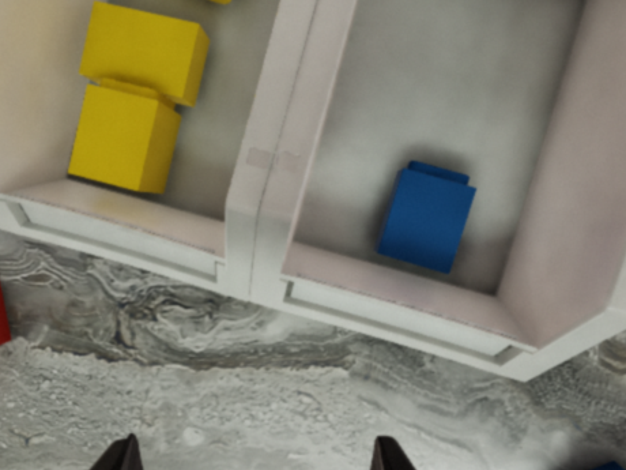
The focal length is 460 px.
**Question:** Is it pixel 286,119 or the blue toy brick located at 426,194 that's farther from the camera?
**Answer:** blue toy brick located at 426,194

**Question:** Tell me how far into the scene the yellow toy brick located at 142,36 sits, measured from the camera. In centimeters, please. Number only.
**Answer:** 19.4

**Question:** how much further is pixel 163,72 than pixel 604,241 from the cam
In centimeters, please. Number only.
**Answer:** 4.0

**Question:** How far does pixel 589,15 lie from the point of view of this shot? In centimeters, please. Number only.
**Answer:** 20.7

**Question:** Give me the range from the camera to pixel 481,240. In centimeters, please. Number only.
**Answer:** 22.0

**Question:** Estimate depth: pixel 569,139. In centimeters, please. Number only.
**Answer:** 19.5

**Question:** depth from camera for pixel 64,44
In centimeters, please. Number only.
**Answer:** 19.5

